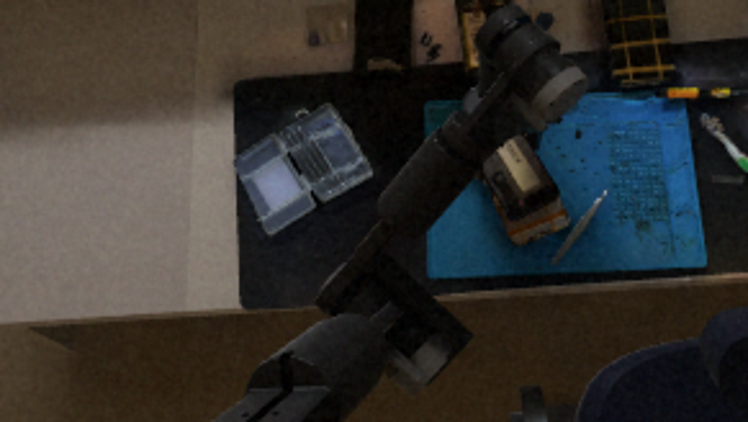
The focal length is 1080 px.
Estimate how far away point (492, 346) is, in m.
2.05
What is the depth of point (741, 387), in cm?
54.2
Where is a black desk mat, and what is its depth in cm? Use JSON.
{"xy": [728, 248], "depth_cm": 130.9}
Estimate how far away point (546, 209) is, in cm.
132.0
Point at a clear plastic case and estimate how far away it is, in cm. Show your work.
Pixel: (273, 168)
Endpoints: (249, 195), (351, 134)
Span in the image = √((351 − 249)² + (195 − 134)²) = 119 px
Real span ≈ 15.0 cm
Distance from the camera = focal length × real span / span in the image = 1080 × 15.0 / 119 = 136.1 cm
